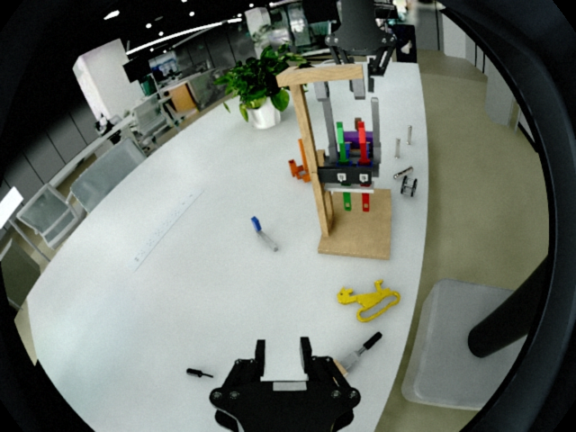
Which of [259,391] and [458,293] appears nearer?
[259,391]

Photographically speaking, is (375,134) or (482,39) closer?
(482,39)

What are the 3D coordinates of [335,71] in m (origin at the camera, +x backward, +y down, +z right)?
(-0.185, -0.132, 0.043)

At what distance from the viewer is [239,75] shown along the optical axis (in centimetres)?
73.8

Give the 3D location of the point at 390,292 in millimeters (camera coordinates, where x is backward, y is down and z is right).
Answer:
(-314, 114, 152)

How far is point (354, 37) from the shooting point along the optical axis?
0.731 ft

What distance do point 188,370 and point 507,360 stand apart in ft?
3.149

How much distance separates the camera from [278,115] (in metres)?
0.849

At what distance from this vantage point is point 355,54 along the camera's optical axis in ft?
0.808

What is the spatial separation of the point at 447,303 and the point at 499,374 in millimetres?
357

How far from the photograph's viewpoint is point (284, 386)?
11.7 centimetres

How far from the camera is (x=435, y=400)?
470 millimetres

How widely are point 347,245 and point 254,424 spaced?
1.083ft

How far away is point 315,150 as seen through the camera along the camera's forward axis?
0.302 metres

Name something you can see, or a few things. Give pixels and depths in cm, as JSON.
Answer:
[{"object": "wooden block", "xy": [340, 365], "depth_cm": 24.3}, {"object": "green potted plant", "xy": [267, 103], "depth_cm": 79.2}]

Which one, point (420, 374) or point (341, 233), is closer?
point (341, 233)

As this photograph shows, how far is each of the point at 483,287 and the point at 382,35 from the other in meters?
0.936

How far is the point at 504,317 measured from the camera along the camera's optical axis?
0.383 metres
